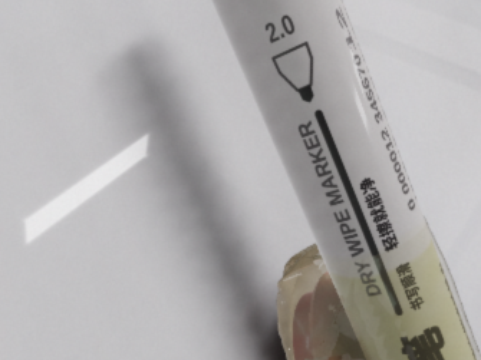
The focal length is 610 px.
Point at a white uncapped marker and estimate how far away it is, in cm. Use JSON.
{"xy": [378, 293], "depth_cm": 8.5}
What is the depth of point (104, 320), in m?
0.08
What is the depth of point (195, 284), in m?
0.10
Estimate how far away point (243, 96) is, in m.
0.12
